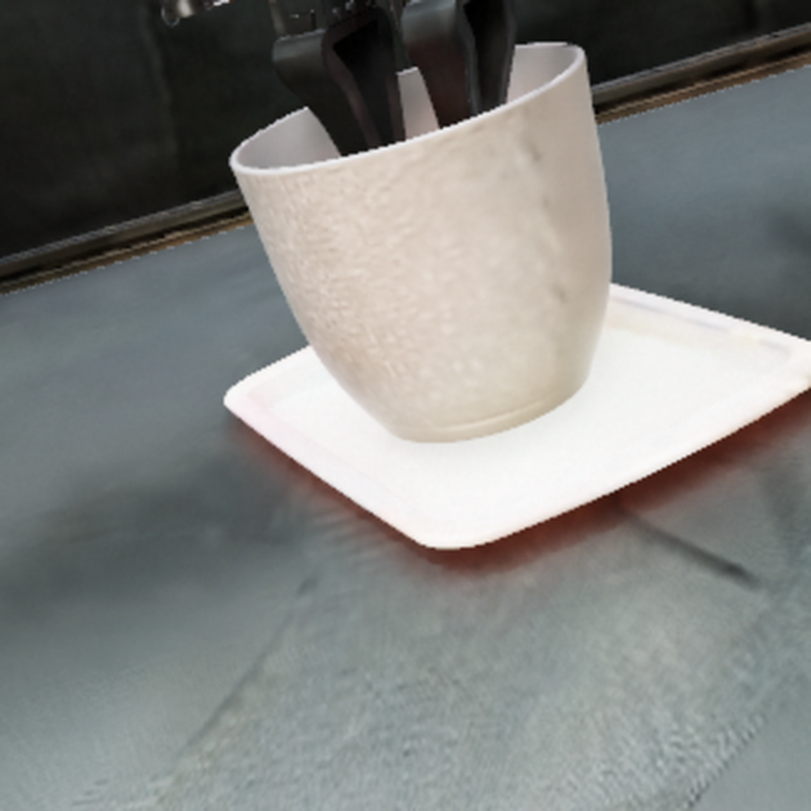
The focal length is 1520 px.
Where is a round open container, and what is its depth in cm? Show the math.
Pixel: (506, 245)
Endpoints: (293, 310), (606, 195)
Size in the image = sqrt((606 - 293)^2 + (310 - 195)^2) = 333 px
True size ≈ 11.0 cm
Distance = focal length * true size / size in the image = 1520 * 11.0 / 333 = 50.2 cm
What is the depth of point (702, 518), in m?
0.430
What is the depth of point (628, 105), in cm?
87.2
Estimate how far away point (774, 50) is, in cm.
84.9
